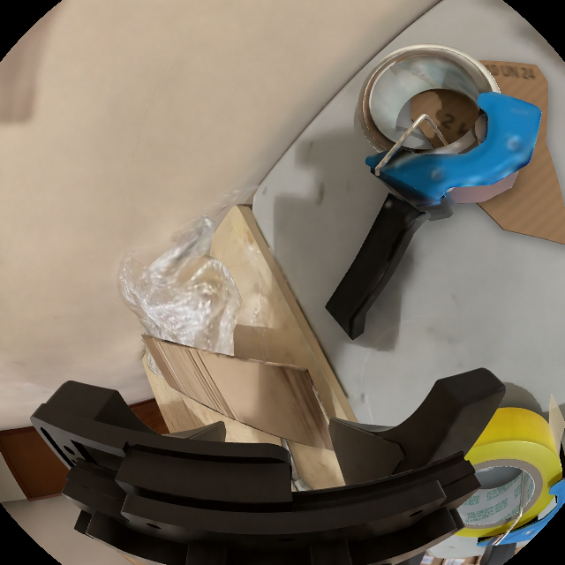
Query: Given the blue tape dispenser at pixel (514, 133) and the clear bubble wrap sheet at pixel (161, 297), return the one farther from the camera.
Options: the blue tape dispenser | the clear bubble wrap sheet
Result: the clear bubble wrap sheet
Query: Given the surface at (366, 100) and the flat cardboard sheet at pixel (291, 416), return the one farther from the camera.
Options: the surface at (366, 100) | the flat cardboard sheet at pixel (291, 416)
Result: the flat cardboard sheet at pixel (291, 416)
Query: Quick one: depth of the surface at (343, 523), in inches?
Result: 0.8 in
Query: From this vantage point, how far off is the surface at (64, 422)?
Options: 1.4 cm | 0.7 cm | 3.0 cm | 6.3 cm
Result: 3.0 cm
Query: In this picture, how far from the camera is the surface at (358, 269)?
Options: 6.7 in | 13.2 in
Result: 6.7 in
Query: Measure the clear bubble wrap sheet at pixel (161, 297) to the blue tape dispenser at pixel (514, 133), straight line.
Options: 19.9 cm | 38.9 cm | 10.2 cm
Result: 38.9 cm
